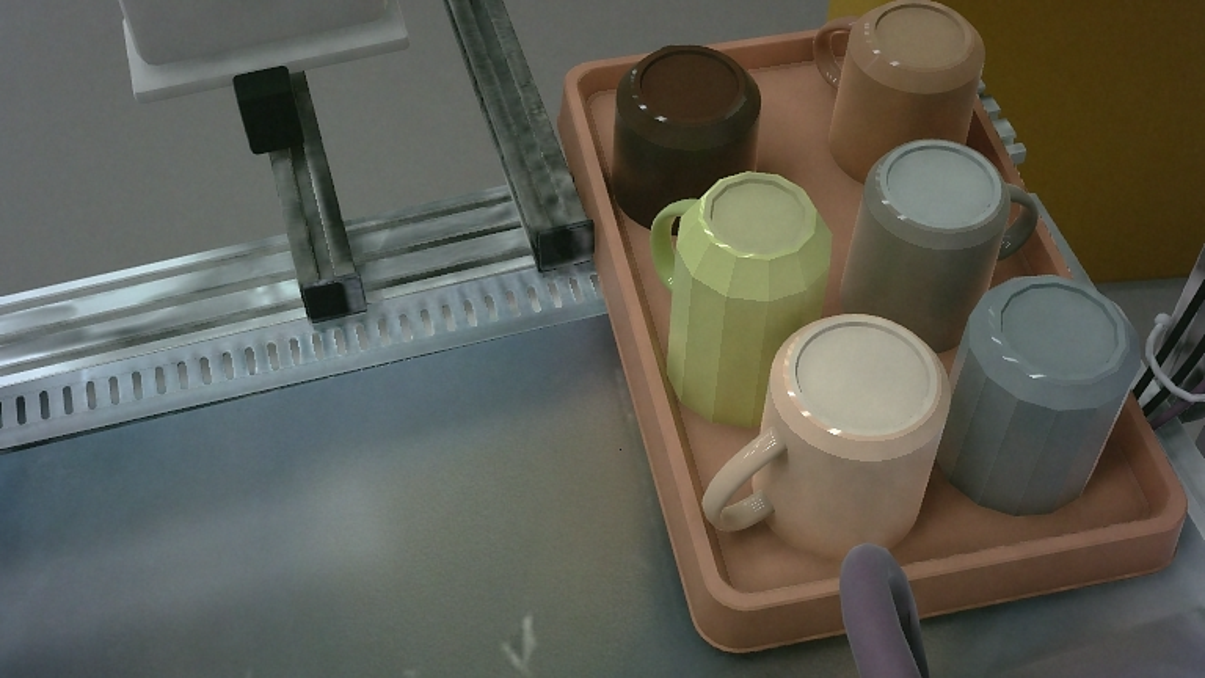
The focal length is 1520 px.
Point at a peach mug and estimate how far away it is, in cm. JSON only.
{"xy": [810, 476], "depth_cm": 63.7}
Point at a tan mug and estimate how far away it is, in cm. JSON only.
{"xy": [887, 101], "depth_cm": 77.1}
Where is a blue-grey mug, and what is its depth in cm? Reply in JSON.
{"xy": [1064, 344], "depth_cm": 64.1}
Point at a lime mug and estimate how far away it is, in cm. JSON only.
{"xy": [714, 358], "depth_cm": 68.8}
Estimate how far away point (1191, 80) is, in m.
1.499
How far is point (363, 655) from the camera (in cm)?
67.9
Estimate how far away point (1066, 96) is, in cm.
150.3
